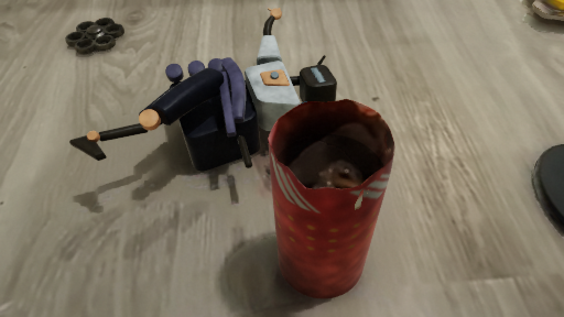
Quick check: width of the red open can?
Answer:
0.055 metres, roughly.
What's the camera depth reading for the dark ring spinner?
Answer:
Depth: 0.467 metres.
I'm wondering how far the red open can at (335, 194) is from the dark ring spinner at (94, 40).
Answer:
Looks like 0.400 metres.
